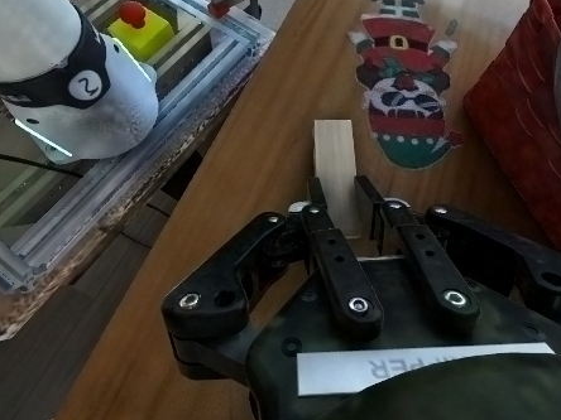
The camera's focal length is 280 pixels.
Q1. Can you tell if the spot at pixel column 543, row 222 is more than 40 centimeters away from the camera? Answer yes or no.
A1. no

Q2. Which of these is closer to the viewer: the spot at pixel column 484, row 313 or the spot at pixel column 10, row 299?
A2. The spot at pixel column 484, row 313 is the nearer one.

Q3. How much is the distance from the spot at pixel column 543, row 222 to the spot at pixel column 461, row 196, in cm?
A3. Around 5.0 centimeters.

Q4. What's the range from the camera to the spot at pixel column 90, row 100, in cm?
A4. 31.6 centimeters.

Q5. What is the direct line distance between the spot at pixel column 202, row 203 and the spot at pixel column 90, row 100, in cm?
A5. ~23.7 centimeters

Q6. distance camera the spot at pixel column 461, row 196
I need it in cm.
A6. Roughly 17.9 centimeters from the viewpoint.

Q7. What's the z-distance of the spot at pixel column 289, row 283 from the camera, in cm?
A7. I'd say 17.3 centimeters.

